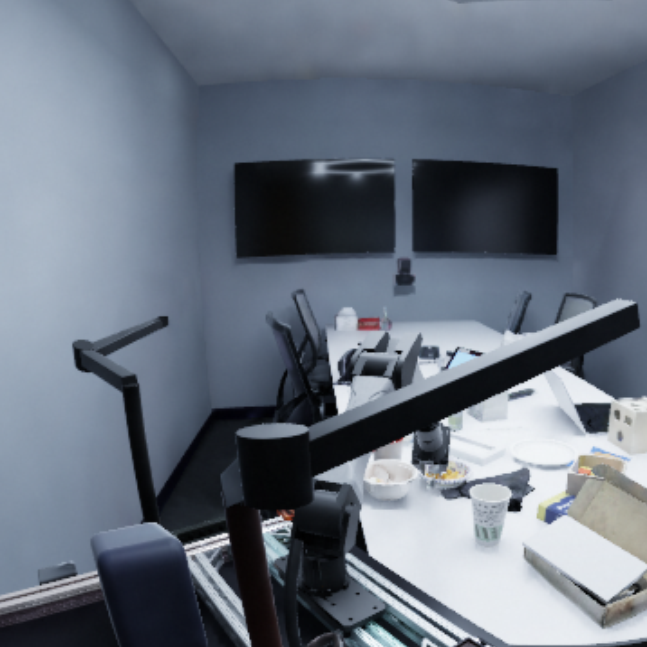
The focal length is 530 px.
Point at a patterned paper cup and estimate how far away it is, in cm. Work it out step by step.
Position in the image: (485, 496)
Edges: (490, 484), (490, 547)
Apparent span = 547 - 484 = 63 px
Real span ≈ 13.7 cm
Distance from the camera = focal length × real span / apparent span = 530 × 13.7 / 63 = 115.3 cm
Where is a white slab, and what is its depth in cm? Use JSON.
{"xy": [562, 552], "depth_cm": 94.1}
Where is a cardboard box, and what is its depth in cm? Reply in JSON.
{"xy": [615, 505], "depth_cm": 100.3}
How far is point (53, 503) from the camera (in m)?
1.556
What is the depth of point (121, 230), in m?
2.263
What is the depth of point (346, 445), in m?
0.276
